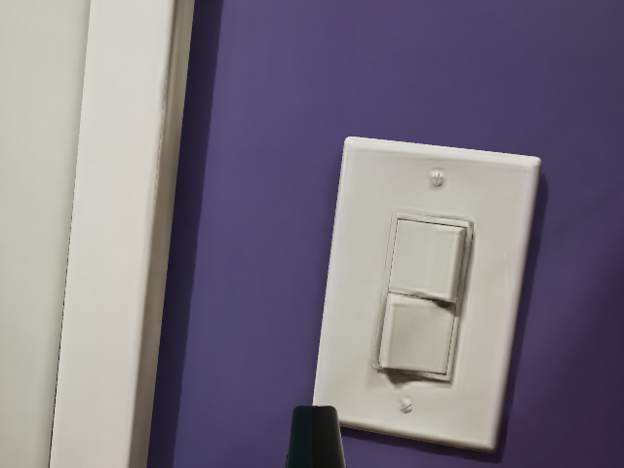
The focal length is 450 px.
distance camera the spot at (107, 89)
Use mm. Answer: about 189 mm
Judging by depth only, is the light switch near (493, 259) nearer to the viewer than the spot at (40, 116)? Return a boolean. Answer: true
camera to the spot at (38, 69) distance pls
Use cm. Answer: about 21.2 cm
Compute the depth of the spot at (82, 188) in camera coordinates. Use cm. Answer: about 19.3 cm
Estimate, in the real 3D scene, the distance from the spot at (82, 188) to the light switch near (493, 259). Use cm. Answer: about 17.6 cm
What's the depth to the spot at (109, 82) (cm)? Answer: about 18.9 cm
